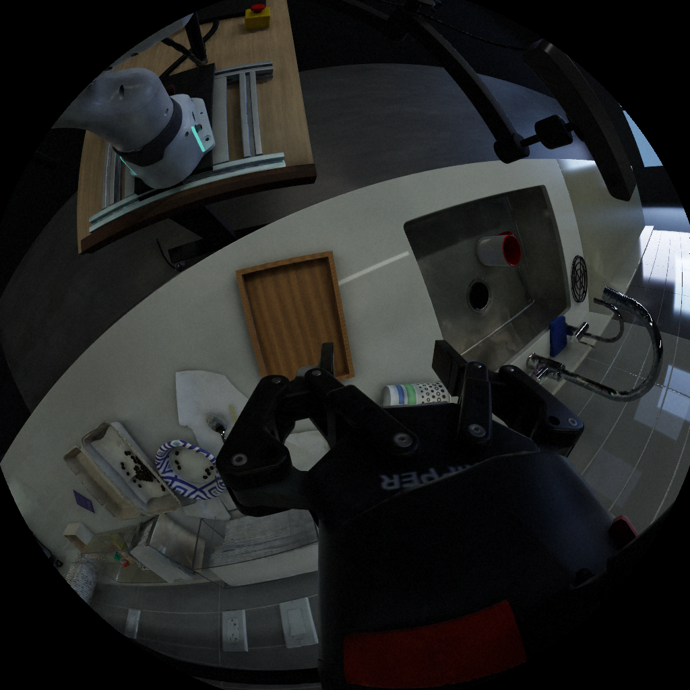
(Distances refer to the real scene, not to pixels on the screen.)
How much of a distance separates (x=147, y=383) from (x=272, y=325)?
267mm

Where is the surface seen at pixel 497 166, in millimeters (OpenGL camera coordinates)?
(373, 438, -426)

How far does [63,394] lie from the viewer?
0.971 ft

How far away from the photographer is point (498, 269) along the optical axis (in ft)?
2.262

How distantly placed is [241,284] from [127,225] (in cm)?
31.3

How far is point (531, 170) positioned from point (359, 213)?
0.583 m

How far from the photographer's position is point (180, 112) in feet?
0.688

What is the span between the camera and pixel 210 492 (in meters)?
0.402

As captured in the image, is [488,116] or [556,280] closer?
[488,116]

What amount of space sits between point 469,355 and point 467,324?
94 millimetres

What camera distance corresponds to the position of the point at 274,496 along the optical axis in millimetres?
66

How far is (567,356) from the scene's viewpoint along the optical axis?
566 millimetres

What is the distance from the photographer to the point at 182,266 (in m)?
1.001

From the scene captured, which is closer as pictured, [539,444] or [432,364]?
[539,444]

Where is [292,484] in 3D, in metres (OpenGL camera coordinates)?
(-0.016, -0.043, -0.069)

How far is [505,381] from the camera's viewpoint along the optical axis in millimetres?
111

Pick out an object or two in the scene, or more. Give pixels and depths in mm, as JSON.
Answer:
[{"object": "clear organizer bin", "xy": [131, 531], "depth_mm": 368}, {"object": "napkin", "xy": [200, 507], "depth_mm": 431}, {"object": "clamshell box", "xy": [100, 484], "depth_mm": 353}, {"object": "blue patterned paper plate", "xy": [168, 469], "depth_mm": 382}]

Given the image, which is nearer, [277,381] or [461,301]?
[277,381]
